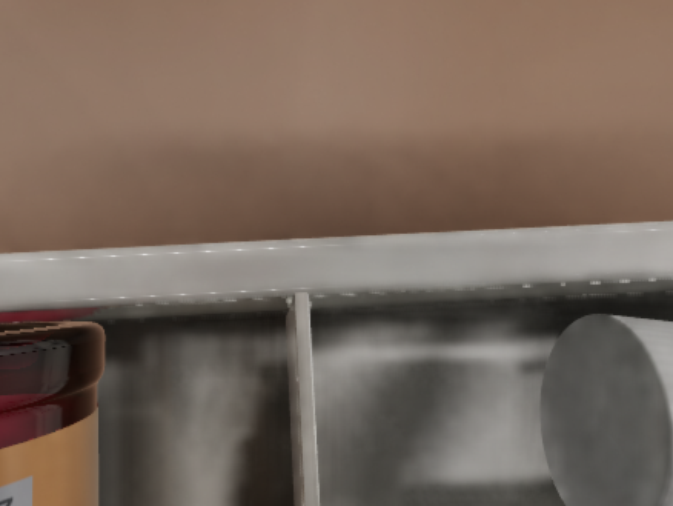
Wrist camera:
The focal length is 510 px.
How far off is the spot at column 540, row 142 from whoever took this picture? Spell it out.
one hundred twenty-six millimetres
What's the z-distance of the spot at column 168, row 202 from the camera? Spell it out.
one hundred sixteen millimetres
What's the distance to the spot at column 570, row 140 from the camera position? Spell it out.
one hundred twenty-seven millimetres
